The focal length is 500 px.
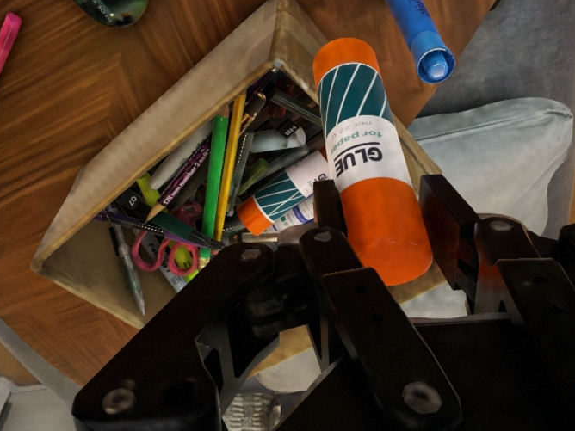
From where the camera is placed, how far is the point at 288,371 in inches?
42.48

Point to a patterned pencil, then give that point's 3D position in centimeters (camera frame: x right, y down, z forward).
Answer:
(193,167), at (-6.6, -3.4, 34.5)

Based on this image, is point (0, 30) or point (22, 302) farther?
point (22, 302)

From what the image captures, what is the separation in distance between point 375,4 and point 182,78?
143 mm

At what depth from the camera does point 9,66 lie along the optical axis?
35.5 centimetres

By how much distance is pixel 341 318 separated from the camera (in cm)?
9.0

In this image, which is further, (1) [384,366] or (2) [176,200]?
(2) [176,200]

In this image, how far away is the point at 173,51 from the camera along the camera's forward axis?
346mm

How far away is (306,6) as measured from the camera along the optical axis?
1.067 ft

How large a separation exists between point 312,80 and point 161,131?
9.8cm

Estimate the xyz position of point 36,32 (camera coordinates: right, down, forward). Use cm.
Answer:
(-17.3, -12.7, 33.8)

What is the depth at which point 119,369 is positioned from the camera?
87mm

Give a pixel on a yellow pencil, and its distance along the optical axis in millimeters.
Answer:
[232, 144], 320 millimeters

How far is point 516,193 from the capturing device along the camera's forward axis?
2.648ft

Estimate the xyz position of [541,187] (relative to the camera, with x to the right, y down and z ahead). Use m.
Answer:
(0.427, -0.047, 0.840)

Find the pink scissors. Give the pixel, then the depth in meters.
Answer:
(134, 253), 0.398 meters

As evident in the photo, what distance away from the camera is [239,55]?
0.920 ft

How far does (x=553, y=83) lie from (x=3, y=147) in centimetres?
85.3

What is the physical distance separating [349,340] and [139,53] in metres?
0.317

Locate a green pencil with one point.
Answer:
[223, 124]

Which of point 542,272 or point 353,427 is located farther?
point 542,272

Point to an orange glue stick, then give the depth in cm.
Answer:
(351, 76), 19.0 cm
